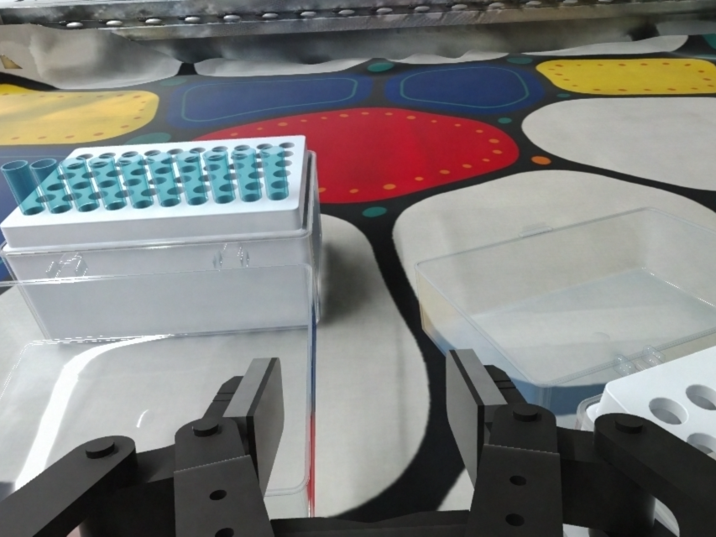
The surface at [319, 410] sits 20 centimeters from the camera.
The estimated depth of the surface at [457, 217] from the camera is 31 centimeters.
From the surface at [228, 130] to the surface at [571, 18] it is 41 centimeters.
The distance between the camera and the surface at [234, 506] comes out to 8 centimeters.
